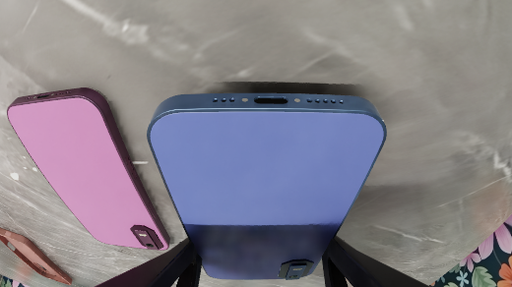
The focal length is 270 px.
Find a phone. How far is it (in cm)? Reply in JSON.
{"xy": [273, 165], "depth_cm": 8.4}
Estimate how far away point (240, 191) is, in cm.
9.4
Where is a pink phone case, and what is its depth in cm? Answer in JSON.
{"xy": [26, 248], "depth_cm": 25.9}
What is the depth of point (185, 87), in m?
0.109
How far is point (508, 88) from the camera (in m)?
0.101
